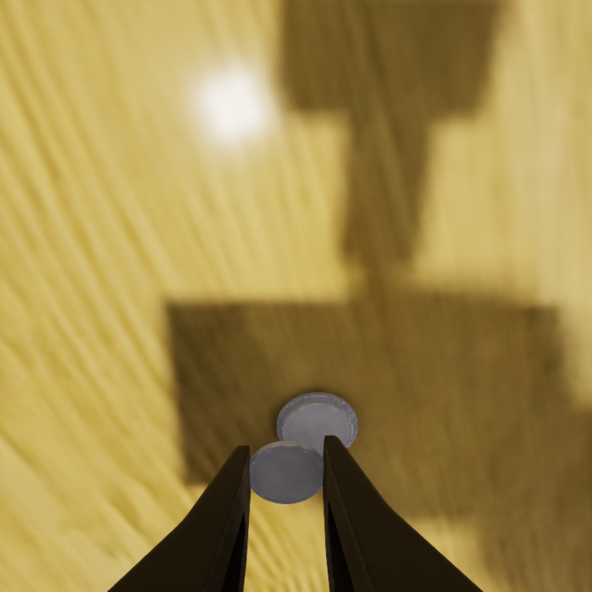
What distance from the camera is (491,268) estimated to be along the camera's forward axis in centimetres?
12.2

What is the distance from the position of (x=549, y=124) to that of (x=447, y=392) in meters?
0.079

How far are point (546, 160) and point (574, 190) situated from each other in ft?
0.037

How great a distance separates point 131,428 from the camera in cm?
14.4

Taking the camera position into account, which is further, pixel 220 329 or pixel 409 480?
pixel 409 480

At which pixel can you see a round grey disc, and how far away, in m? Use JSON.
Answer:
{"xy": [297, 463], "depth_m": 0.109}

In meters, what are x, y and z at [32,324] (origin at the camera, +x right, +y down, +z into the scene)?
(-0.075, 0.008, 0.128)

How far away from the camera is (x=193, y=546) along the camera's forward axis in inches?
2.68

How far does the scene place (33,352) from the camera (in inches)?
5.21

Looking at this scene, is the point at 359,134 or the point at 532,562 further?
the point at 532,562

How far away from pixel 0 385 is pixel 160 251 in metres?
0.069

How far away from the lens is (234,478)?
9.0 centimetres

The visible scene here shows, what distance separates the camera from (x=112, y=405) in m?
0.140

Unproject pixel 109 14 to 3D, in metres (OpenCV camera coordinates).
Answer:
(-0.040, -0.061, 0.097)

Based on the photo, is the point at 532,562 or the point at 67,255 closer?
the point at 67,255

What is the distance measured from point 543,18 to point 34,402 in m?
0.170

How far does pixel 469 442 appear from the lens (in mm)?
147

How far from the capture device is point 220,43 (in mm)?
99
